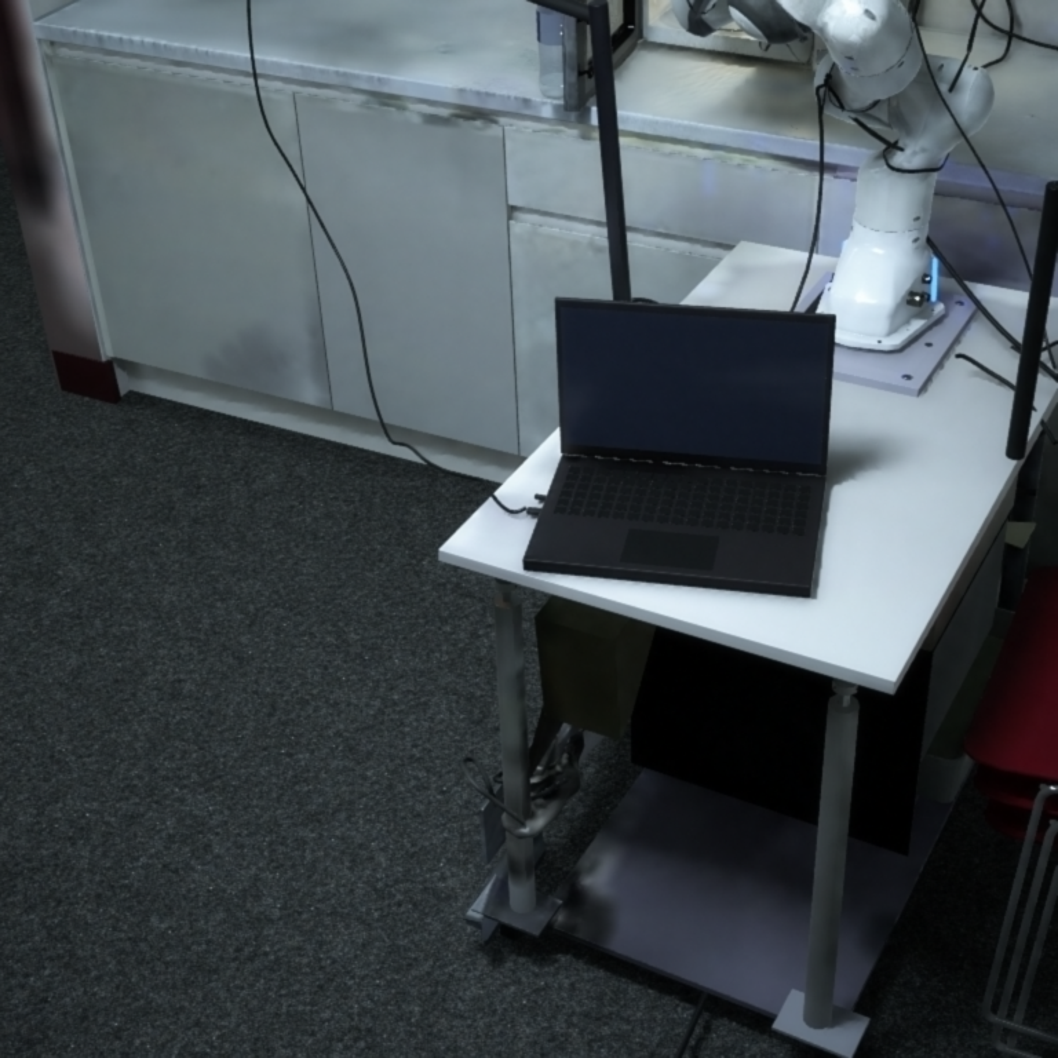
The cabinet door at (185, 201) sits twelve feet from the camera.
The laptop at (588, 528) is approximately one foot in width.
